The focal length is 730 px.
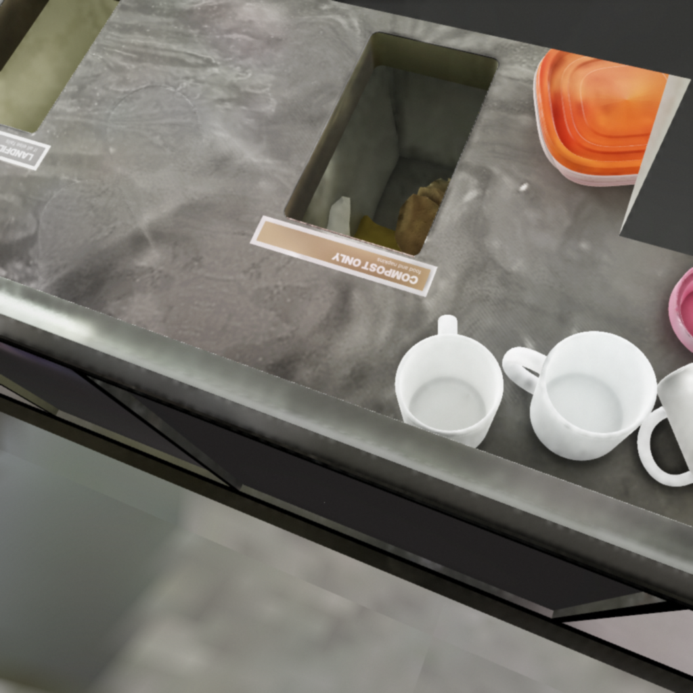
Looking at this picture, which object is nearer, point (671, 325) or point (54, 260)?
point (671, 325)

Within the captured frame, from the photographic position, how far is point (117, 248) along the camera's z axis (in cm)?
72.2

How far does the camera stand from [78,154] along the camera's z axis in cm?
77.0

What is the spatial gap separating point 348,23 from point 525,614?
3.498 feet

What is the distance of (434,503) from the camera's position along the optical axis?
59.7cm

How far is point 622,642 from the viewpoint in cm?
121.8

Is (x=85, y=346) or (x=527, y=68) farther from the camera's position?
(x=527, y=68)

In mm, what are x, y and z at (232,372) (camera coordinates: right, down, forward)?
(-86, 20, 553)

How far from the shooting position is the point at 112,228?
731 millimetres

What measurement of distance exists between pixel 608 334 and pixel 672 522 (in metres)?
0.141

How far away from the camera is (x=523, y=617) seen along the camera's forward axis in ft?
4.428

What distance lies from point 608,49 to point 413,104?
944 millimetres

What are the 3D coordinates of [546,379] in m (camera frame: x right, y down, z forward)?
(0.163, 0.027, 0.595)

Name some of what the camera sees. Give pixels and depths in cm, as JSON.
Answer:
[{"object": "white mug", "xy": [587, 397], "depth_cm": 60.9}]

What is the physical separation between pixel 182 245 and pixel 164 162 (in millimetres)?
103

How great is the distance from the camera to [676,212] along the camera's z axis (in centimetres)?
14.9

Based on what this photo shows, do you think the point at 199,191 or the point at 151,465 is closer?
the point at 199,191

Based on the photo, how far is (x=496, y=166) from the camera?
709 mm
